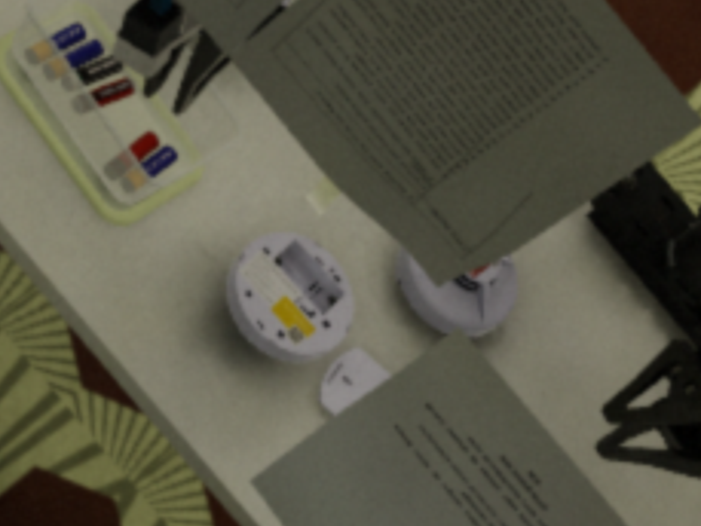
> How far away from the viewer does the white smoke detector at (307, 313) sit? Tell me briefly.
Roughly 8.6 feet from the viewpoint.
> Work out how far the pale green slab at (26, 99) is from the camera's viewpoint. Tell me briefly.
Around 8.6 feet.
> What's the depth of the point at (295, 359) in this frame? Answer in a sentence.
I'd estimate 8.5 feet.
